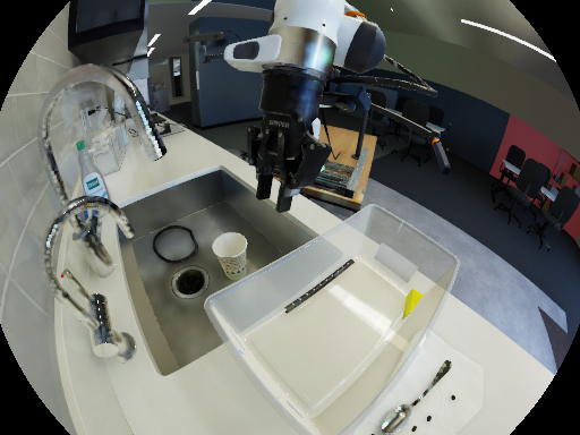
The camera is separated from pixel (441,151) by 47.4 cm.
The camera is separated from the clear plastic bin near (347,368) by 24.2 cm.
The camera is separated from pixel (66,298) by 12.9 cm.
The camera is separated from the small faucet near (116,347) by 17.6 cm.
